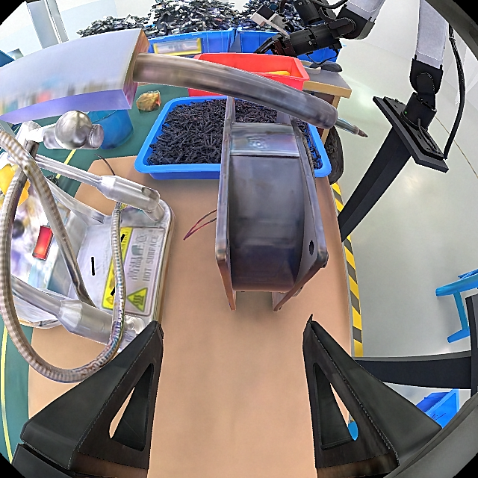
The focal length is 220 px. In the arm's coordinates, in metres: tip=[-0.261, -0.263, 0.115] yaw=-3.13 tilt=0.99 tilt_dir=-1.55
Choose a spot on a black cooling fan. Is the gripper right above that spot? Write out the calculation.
Black cooling fan: pixel (292, 240)
Where the gripper would land: (235, 336)
Error right in the image: about 0.023 m
Error up in the image: about 0.036 m
Image right, in the arm's axes = (cos(yaw), sin(yaw)) = (cos(-3.13), sin(-3.13)) = (-1.000, -0.012)
Image up, in the arm's axes = (-sin(yaw), cos(yaw)) = (0.012, -1.000)
Move = error right * image right + error up * image up = 0.023 * (-1.000, -0.012) + 0.036 * (0.012, -1.000) = (-0.023, -0.036) m
Target = tip + move = (-0.261, -0.263) + (-0.023, -0.036) = (-0.284, -0.299) m
Length of the move = sqrt((-0.023)^2 + (-0.036)^2) = 0.043 m
Lined up (within 0.02 m)? 0.043 >= 0.02, so no
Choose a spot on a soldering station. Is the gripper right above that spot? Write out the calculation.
Soldering station: pixel (107, 87)
Where the gripper would land: (235, 336)
Error right in the image: about -0.044 m
Error up in the image: about 0.064 m
Image right, in the arm's axes = (cos(yaw), sin(yaw)) = (cos(-3.13), sin(-3.13)) = (-1.000, -0.012)
Image up, in the arm's axes = (-sin(yaw), cos(yaw)) = (0.012, -1.000)
Move = error right * image right + error up * image up = -0.044 * (-1.000, -0.012) + 0.064 * (0.012, -1.000) = (0.045, -0.063) m
Target = tip + move = (-0.261, -0.263) + (0.045, -0.063) = (-0.216, -0.326) m
Length of the move = sqrt(0.045^2 + (-0.063)^2) = 0.077 m
Lined up (within 0.02 m)? 0.077 >= 0.02, so no
